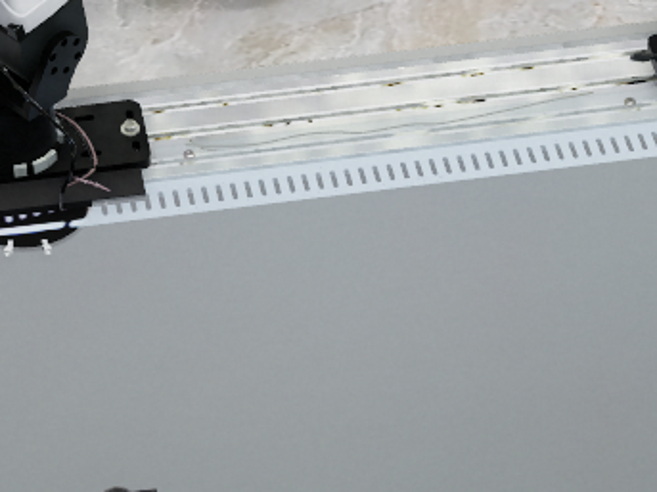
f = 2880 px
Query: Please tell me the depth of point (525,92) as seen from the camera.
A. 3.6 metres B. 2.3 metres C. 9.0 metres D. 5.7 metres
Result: B. 2.3 metres
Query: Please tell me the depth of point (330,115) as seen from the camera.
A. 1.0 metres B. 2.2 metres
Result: B. 2.2 metres
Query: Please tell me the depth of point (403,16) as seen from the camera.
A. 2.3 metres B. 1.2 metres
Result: A. 2.3 metres
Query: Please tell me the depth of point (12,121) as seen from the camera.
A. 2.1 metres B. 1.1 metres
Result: A. 2.1 metres
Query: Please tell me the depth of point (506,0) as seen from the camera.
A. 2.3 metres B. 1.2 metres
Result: A. 2.3 metres
